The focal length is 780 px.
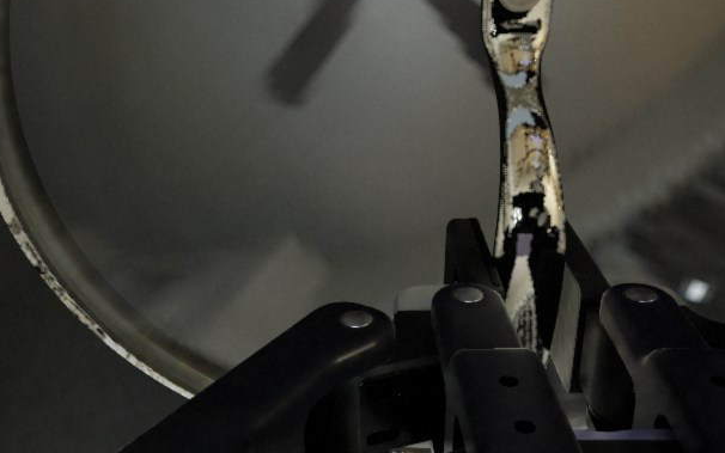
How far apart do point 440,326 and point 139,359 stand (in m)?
0.149

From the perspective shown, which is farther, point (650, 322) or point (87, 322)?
point (87, 322)

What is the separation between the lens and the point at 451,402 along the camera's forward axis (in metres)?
0.104

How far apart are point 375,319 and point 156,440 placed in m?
0.039

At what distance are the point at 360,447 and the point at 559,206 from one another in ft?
0.180

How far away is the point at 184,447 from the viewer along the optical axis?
0.302 feet

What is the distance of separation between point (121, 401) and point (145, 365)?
0.124 meters

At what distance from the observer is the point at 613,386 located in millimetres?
127

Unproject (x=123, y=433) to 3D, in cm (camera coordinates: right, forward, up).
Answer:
(-11.3, 36.6, -9.8)

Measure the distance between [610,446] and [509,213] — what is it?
0.172 ft

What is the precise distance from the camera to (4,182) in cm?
19.8

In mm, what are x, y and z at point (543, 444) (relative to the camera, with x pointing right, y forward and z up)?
(20, 85, -24)

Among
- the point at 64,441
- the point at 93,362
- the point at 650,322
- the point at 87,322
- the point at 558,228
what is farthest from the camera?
the point at 64,441

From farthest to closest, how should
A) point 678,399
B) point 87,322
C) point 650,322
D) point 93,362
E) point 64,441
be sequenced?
point 64,441 → point 93,362 → point 87,322 → point 650,322 → point 678,399

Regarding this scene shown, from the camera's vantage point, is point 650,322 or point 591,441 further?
point 650,322

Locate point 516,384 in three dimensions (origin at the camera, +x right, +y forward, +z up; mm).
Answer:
(19, 97, -20)

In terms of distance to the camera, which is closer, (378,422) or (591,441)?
(591,441)

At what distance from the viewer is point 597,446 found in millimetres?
95

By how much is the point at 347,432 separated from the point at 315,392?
1.8 cm

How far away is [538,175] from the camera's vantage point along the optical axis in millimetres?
138

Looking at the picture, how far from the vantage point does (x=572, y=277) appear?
138mm

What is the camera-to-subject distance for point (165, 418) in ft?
0.319

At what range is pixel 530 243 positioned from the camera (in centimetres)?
13.9
